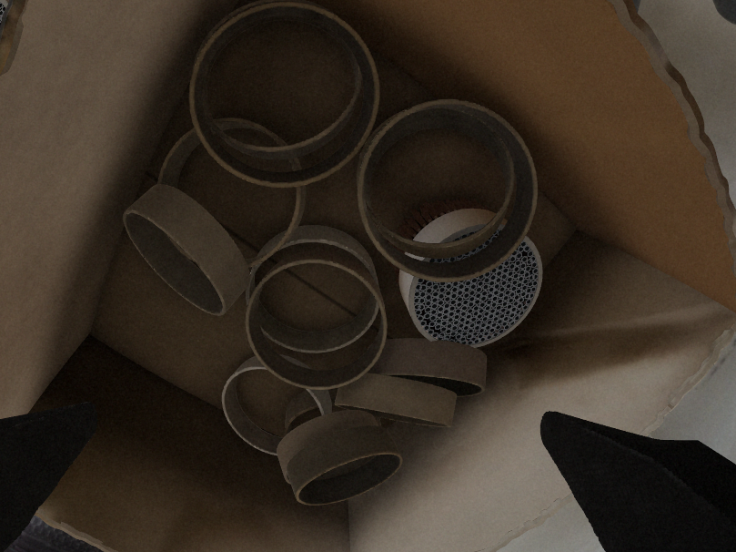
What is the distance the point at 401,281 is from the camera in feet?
0.827

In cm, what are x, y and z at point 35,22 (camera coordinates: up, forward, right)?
(6.4, 5.9, -8.4)

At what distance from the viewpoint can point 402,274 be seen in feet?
0.819

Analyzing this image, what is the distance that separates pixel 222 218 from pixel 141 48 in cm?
14.2

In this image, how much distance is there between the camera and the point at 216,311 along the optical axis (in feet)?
0.778

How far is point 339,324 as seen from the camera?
30.9 centimetres

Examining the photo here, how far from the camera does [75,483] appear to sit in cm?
19.0

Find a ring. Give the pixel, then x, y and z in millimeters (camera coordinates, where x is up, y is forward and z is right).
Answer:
(229,403), at (-111, 315, -118)

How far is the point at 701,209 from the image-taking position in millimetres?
116

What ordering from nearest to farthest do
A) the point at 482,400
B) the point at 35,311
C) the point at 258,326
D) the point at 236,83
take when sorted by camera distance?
the point at 35,311
the point at 236,83
the point at 258,326
the point at 482,400

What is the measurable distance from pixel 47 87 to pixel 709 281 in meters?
0.279

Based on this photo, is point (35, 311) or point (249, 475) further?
point (249, 475)

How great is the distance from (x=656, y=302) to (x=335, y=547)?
32.3 centimetres

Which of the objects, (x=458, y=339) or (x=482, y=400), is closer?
(x=458, y=339)

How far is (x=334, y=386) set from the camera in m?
0.258

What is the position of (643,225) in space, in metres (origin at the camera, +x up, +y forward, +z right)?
(0.025, 0.171, 0.144)

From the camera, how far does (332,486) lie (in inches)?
12.18

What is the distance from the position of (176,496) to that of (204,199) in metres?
0.223
